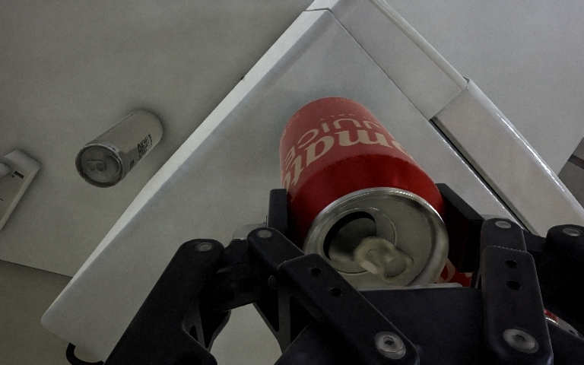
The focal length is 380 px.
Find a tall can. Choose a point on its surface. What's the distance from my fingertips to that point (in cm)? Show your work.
Where the fingertips would meet: pixel (353, 200), depth ~ 17.4 cm
Tall can: pixel (103, 169), depth ~ 44.1 cm
Ahead = object depth - fingertip depth = 44.1 - 17.4 = 26.7 cm
Right of the fingertips ~ -24.8 cm
Down from the fingertips ~ -2.3 cm
Distance = sqrt(ahead**2 + right**2 + down**2) = sqrt(26.7**2 + (-24.8)**2 + (-2.3)**2) = 36.5 cm
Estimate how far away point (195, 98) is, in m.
0.560
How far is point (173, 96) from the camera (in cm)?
55.8
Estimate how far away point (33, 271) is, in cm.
67.7
